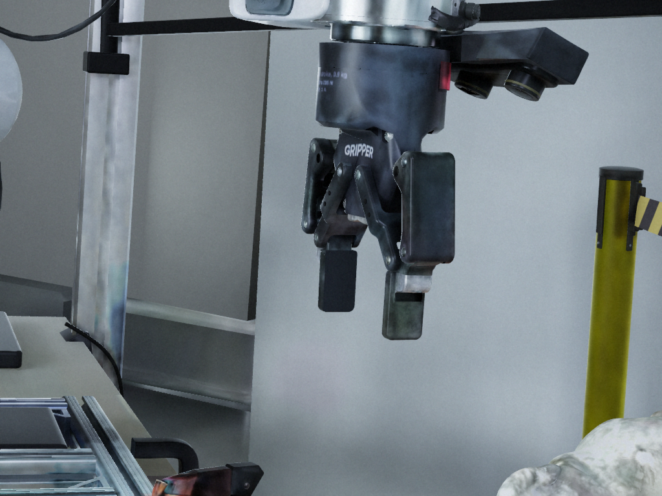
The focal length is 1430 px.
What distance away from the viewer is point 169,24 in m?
1.912

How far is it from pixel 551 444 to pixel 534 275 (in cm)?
31.4

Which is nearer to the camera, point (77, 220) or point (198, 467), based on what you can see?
point (198, 467)

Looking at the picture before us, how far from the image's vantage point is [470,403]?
8.933 ft

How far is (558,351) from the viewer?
103.23 inches

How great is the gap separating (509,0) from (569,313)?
0.582 m

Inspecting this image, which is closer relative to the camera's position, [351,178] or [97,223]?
[351,178]

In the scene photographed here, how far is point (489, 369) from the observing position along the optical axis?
2.696 metres

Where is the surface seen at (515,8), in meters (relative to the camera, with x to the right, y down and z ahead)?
(0.182, -0.237, 1.411)

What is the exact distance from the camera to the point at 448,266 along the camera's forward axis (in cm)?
272.1

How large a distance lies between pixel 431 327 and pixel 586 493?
6.115 ft

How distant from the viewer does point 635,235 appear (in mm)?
2220

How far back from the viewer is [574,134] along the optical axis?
101.21 inches

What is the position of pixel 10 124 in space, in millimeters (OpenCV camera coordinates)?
(-262, -101, 1169)

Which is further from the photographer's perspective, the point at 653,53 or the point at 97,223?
the point at 653,53

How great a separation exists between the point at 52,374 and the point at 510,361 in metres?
1.073

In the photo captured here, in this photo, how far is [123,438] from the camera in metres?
1.570
